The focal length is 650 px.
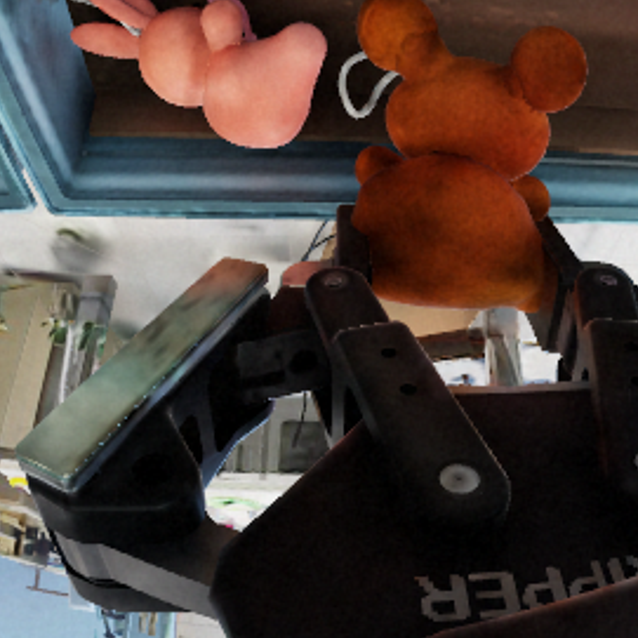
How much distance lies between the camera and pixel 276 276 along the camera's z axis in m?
1.651

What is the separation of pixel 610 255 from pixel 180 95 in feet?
5.067

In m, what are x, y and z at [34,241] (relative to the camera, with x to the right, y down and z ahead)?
(-0.729, -0.181, 1.556)

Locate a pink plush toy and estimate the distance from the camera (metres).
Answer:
(196, 60), 0.176 metres

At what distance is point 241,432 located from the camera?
12.2 cm

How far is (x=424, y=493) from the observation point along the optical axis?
7.3 centimetres

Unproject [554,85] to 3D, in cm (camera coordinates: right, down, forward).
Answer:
(4.8, -4.7, 12.1)

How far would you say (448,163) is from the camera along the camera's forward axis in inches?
5.24

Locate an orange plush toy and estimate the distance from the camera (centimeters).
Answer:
(469, 158), 13.6 centimeters

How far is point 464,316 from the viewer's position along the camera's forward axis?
4.814 ft

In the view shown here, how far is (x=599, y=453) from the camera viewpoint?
0.082 m

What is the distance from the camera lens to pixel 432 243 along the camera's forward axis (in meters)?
0.130

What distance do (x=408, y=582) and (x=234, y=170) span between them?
171 millimetres

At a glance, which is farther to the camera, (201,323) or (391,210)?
(391,210)

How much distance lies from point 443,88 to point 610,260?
157.7 centimetres

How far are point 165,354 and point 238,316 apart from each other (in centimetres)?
1.8

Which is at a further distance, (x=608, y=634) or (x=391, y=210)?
(x=391, y=210)

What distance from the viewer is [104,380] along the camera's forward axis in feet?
0.296

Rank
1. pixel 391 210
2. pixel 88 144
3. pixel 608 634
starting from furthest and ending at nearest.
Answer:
pixel 88 144
pixel 391 210
pixel 608 634
